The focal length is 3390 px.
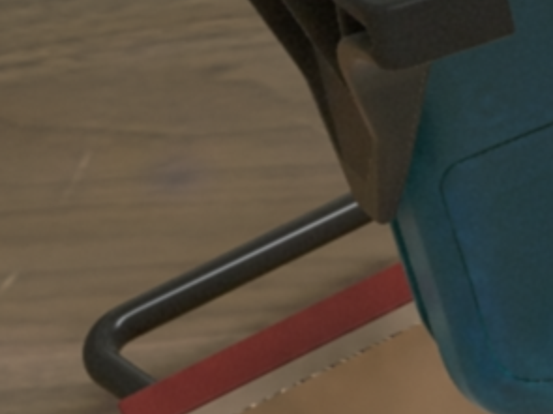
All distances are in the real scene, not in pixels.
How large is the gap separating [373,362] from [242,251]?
8.6cm

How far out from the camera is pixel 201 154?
0.819 meters

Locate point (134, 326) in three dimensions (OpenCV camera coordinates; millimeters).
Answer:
(-32, 27, 751)

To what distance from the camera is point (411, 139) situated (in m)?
0.571

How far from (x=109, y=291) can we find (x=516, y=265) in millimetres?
221

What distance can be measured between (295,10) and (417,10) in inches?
3.13

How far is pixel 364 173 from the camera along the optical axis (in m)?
0.591

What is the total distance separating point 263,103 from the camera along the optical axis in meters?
0.826

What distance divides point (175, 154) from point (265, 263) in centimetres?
7.1

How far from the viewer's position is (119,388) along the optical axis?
735 millimetres

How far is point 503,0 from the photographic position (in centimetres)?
49.2

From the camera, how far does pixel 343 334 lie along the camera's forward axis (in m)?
0.677

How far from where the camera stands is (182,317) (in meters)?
0.794

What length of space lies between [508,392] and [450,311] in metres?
0.018

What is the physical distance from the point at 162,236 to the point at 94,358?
71 mm

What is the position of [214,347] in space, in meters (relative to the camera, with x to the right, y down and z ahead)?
(-0.014, 0.033, 0.788)

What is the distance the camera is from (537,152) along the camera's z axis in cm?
59.2

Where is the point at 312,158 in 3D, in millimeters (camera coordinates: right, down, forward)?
(9, -12, 815)
